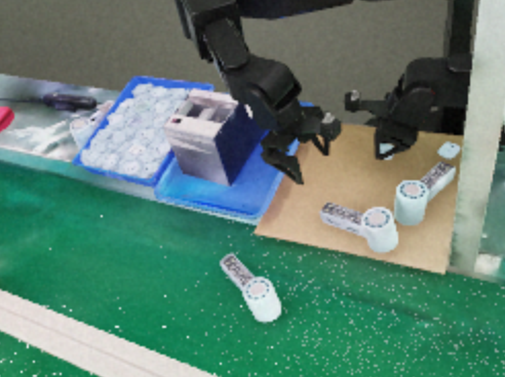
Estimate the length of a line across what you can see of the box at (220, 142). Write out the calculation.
Actual size ≈ 18.4 cm
Edges: (173, 112), (247, 159)
Apparent size = √((247 - 173)² + (159 - 112)²) = 88 px
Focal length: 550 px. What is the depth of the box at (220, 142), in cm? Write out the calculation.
Distance = focal length × actual size / apparent size = 550 × 18.4 / 88 = 115.0 cm
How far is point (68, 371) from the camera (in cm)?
101.5
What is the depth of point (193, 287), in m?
1.06
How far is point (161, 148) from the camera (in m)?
1.24
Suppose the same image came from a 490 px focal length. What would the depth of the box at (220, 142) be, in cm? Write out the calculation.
Distance = focal length × actual size / apparent size = 490 × 18.4 / 88 = 102.5 cm
